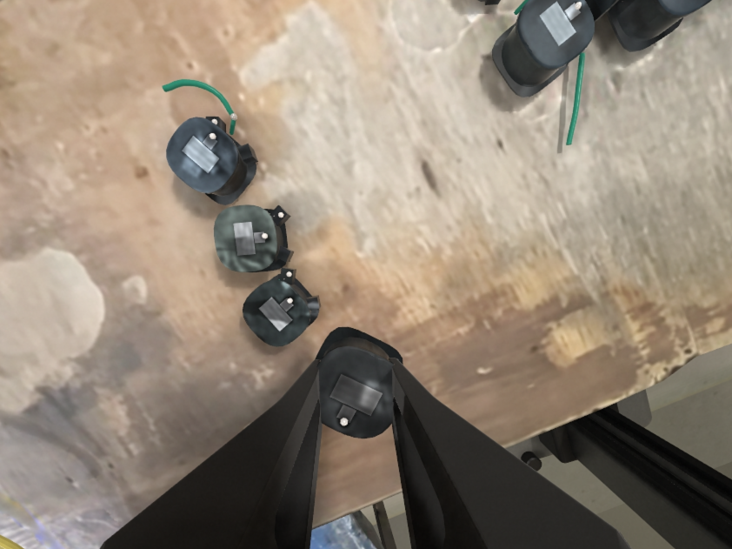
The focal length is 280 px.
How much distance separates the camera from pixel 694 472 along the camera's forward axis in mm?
462

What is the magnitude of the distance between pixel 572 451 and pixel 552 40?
2.721 ft

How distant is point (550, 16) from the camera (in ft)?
0.47

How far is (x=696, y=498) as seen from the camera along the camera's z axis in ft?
1.39

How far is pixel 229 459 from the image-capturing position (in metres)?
0.05

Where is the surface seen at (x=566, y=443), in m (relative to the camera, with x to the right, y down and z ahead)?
(0.461, 0.400, 0.648)

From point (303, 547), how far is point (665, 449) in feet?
2.41

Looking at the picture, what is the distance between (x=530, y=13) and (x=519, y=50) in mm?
13

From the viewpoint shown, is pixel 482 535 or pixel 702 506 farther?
pixel 702 506

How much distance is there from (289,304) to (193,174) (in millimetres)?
82

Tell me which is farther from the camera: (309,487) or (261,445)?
(309,487)

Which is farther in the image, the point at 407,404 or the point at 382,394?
the point at 382,394

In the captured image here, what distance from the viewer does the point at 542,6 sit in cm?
14.2

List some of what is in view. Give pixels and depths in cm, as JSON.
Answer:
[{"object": "yellow wire", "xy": [4, 545], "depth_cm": 13.3}, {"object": "black component", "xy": [369, 384], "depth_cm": 9.6}]

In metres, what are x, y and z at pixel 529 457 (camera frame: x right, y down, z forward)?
(0.417, 0.483, 0.714)

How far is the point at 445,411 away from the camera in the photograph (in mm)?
66

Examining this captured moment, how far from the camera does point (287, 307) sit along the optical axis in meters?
0.14

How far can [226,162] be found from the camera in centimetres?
13.8
